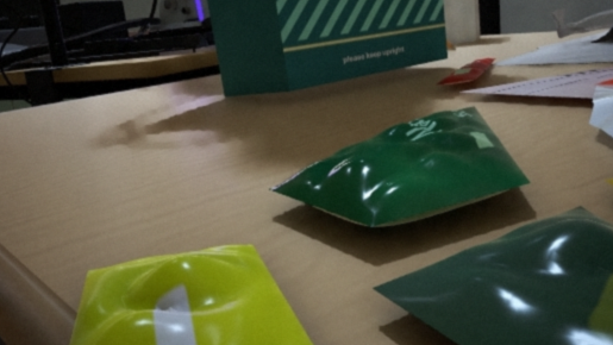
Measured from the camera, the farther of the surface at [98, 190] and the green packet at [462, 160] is the surface at [98, 190].
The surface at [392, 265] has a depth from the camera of 16.0 cm.
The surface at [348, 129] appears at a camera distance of 34.9 cm.
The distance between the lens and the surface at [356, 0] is 52.0 cm.
